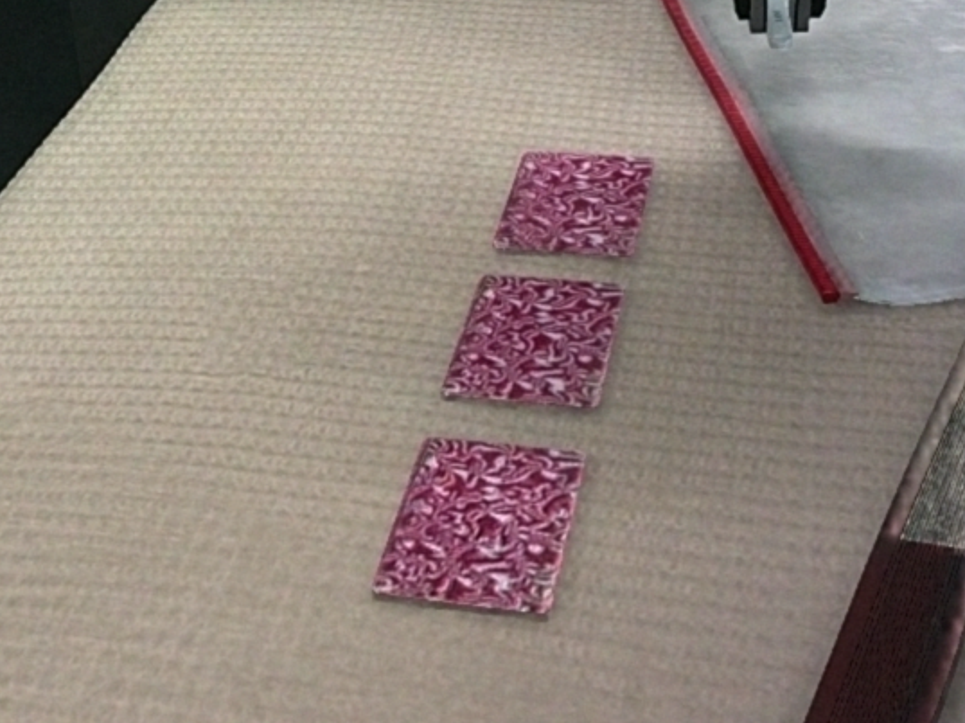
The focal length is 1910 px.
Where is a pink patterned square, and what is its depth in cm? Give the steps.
Pixel: (460, 506)
Edge pixels: (397, 512), (567, 533)
Size in the image = √((567 - 397)² + (533 - 512)²) = 171 px
Actual size ≈ 5.8 cm
Depth = focal length × actual size / size in the image = 1910 × 5.8 / 171 = 64.8 cm
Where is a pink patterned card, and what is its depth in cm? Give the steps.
Pixel: (592, 186)
Edge pixels: (508, 198), (643, 207)
Size in the image = √((643 - 508)² + (207 - 198)²) = 135 px
Actual size ≈ 5.7 cm
Depth = focal length × actual size / size in the image = 1910 × 5.7 / 135 = 80.6 cm
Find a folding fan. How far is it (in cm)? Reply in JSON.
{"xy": [883, 666], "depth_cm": 55.6}
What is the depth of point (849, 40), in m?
0.924
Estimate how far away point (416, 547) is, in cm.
63.5
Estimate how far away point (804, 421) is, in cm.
67.7
